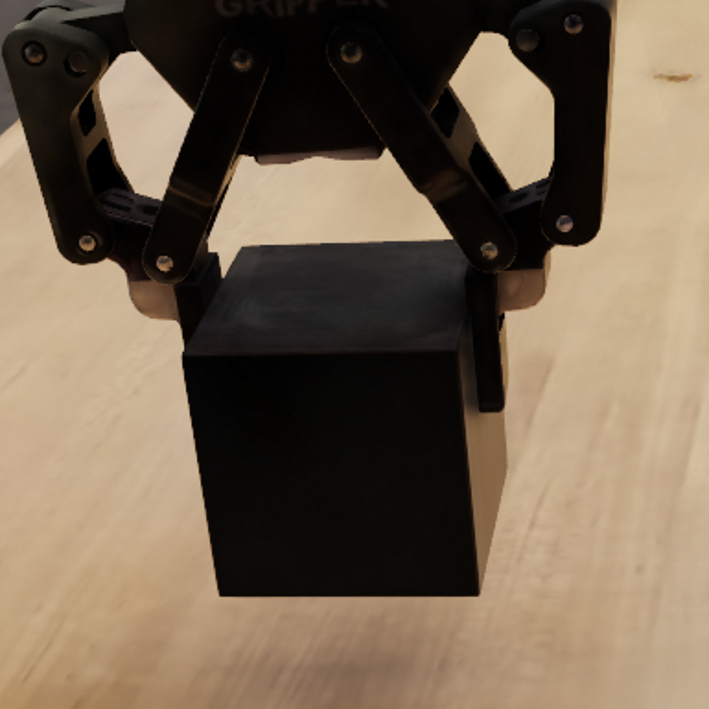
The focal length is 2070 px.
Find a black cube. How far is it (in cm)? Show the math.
Pixel: (334, 466)
Endpoints: (339, 243), (349, 596)
Apparent span = √((349 − 339)² + (596 − 243)²) = 353 px
True span ≈ 9.1 cm
Depth = focal length × true span / apparent span = 2070 × 9.1 / 353 = 53.4 cm
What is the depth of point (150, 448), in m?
0.68
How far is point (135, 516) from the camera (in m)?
0.64
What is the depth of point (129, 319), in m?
0.78
